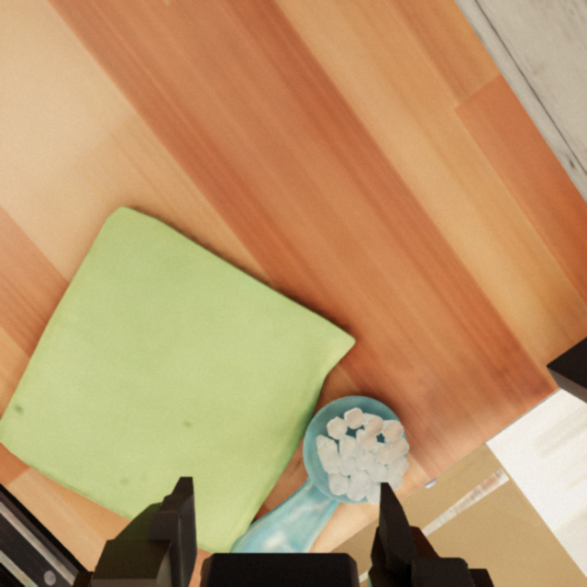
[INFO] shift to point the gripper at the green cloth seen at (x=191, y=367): 0.03 m to the left, 0.02 m up
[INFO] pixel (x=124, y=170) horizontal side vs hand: left
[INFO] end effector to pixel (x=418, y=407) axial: 0.06 m
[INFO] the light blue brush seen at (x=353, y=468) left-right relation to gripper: right
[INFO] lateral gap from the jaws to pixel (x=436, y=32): 0.05 m to the right
